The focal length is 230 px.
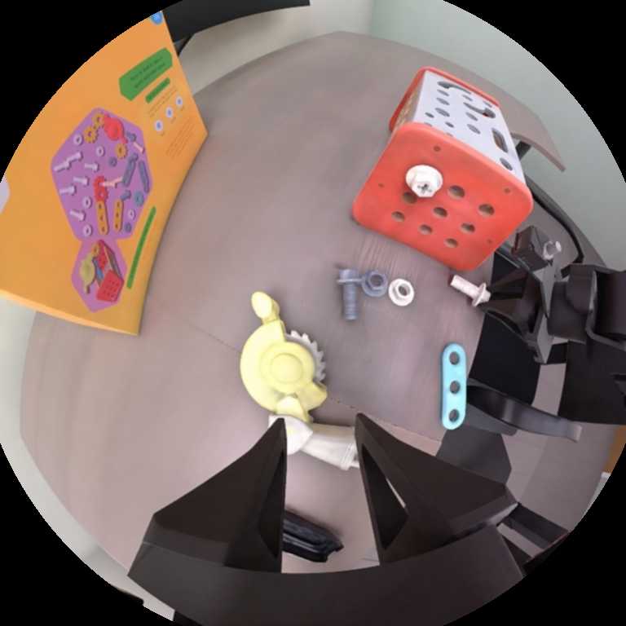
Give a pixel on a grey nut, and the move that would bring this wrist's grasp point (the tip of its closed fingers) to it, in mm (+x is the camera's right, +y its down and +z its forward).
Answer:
(378,291), offset (71, -78, 156)

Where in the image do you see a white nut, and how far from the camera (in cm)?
[408, 298], 24.7 cm

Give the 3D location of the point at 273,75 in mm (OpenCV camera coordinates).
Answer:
(-108, -649, 394)

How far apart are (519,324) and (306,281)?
0.237 meters

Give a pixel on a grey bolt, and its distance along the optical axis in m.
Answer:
[350, 276], 0.237 m

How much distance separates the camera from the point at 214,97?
14.64 inches

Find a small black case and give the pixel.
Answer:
(301, 535)

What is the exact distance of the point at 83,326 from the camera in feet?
0.826

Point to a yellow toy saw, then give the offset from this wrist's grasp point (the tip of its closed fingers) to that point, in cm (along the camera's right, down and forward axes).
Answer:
(287, 359), offset (-2.6, -1.4, 9.6)

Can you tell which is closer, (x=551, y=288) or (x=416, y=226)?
(x=551, y=288)

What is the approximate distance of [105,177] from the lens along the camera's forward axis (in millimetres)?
147

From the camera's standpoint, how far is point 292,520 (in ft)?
0.610

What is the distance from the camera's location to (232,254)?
0.272 m

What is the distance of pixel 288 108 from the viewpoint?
1.132 feet

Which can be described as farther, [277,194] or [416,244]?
[277,194]

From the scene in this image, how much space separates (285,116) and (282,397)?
475 mm

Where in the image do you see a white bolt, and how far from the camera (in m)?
(429, 184), 0.154 m

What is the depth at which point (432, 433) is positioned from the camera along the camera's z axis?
0.743 ft

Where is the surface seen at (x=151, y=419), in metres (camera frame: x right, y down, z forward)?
(-0.208, 0.137, 0.228)

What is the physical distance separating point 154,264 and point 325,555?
0.448 metres

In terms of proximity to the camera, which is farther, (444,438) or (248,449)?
(444,438)

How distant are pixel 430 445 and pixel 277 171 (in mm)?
422

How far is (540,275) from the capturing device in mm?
124
